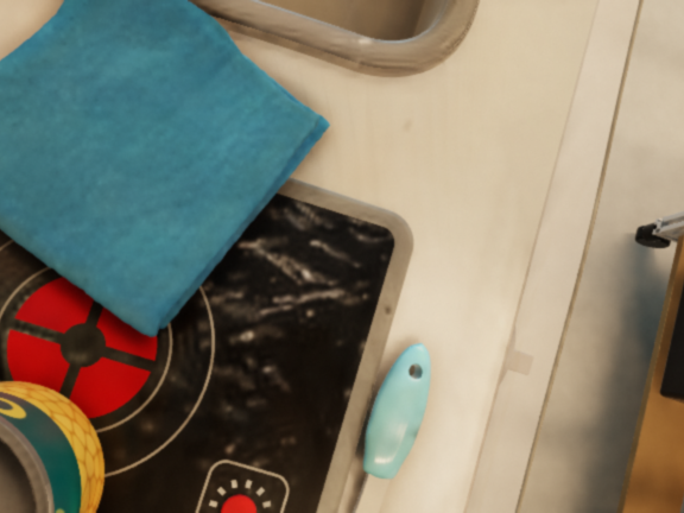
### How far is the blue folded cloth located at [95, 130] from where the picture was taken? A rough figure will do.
9 inches

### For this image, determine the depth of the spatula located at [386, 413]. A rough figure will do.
9 inches

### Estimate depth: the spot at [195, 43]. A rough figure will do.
9 inches

